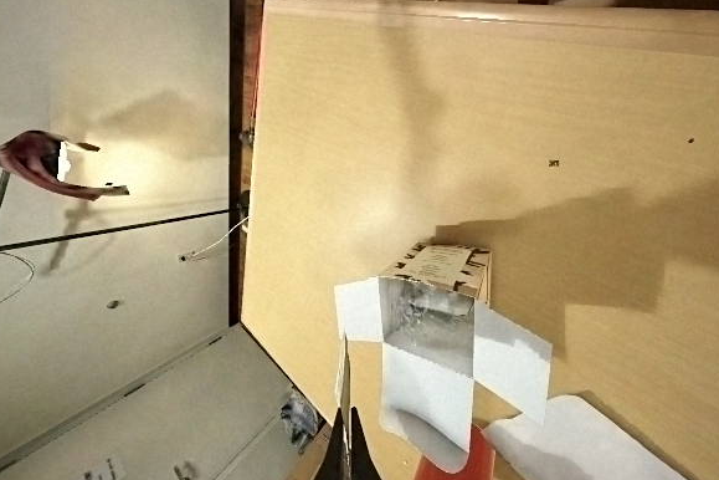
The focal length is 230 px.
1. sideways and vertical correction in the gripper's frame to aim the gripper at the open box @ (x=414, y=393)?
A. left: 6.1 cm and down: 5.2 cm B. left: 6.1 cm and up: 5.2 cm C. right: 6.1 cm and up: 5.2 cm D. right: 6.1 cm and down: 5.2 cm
D.
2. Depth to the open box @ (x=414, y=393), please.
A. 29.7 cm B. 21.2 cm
B.
